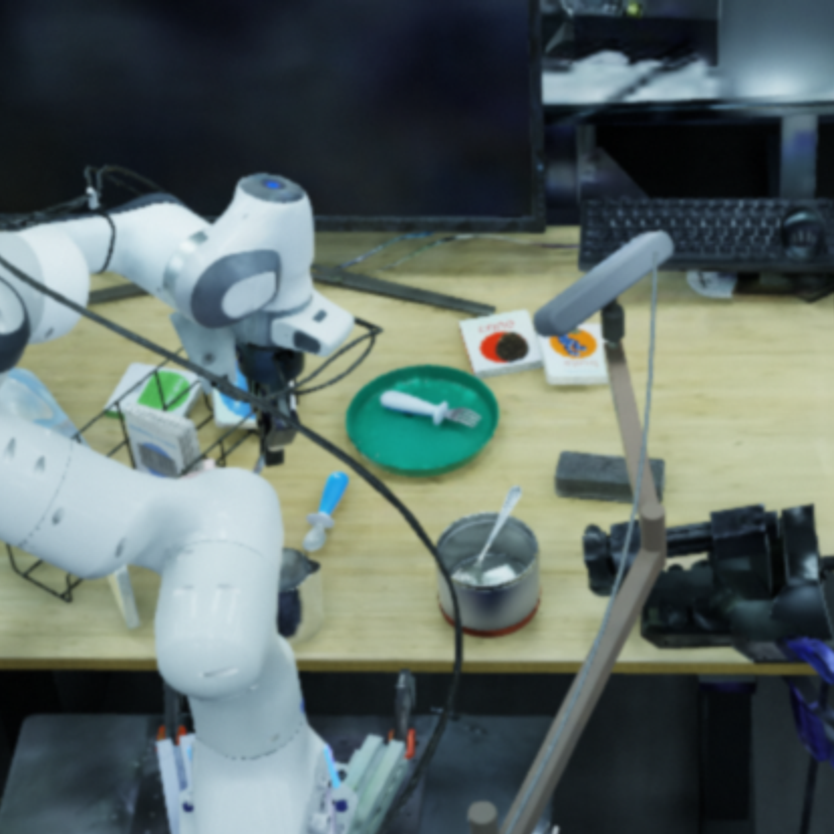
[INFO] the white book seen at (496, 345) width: 0.3 feet.
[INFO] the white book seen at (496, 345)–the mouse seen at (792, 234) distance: 1.3 feet.
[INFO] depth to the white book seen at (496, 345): 10.0 feet.
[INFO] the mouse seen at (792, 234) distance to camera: 10.0 feet.
